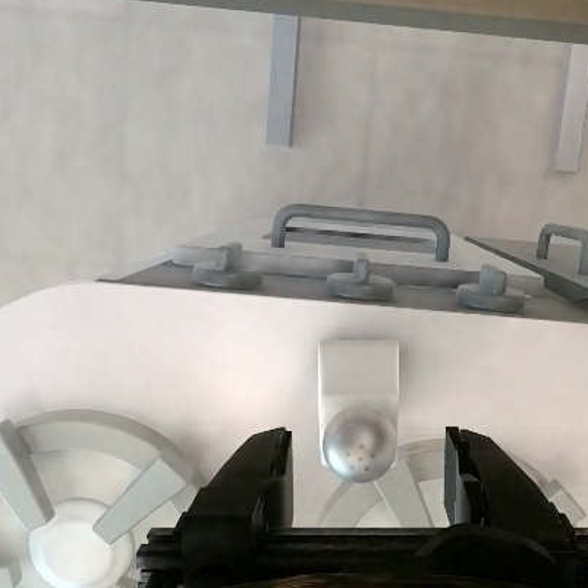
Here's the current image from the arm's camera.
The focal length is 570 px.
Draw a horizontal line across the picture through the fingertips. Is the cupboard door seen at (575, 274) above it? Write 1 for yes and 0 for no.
1.
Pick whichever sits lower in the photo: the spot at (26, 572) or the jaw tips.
In the photo, the spot at (26, 572) appears lower than the jaw tips.
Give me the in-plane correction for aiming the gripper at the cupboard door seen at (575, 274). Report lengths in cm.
Shift it 14.1cm to the right and 1.8cm up.
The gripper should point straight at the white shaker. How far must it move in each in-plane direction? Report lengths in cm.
The offset is 0.4cm to the left and 0.7cm up.
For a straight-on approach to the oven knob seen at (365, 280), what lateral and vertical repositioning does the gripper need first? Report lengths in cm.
0.1cm to the left and 3.1cm up in the gripper's own frame.
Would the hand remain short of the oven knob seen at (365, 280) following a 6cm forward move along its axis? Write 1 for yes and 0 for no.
1
